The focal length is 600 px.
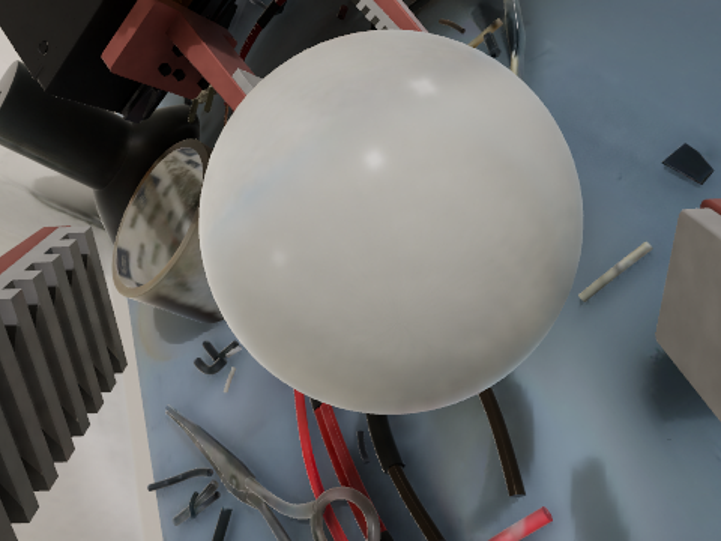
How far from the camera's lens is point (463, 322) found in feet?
0.234

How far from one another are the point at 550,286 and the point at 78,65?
17.3cm

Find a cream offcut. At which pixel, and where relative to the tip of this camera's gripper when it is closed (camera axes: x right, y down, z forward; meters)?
(597, 287), offset (0.066, 0.003, 0.100)

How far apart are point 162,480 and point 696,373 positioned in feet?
0.893

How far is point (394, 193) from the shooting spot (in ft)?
0.220

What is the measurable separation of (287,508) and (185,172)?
19.1 cm

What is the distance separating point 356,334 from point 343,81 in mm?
30

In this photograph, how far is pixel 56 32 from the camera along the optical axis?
185 mm

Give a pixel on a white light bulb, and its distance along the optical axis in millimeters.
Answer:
[403, 182], 67 millimeters

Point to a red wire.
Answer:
(304, 433)

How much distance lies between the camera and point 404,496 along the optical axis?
19.0cm

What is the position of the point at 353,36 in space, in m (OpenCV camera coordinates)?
(-0.001, -0.032, 0.081)

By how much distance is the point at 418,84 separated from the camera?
7.1cm

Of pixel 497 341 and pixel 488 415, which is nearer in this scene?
pixel 497 341

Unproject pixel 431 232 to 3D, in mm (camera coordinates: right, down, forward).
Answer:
(8, -4, 67)

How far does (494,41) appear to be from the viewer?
23.9 cm

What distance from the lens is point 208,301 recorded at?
290 millimetres

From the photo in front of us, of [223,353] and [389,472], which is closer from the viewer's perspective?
[389,472]

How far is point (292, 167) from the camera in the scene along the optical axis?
7.0 centimetres

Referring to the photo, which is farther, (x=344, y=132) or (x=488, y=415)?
(x=488, y=415)

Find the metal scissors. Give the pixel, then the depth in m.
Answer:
[241, 478], 0.248 m
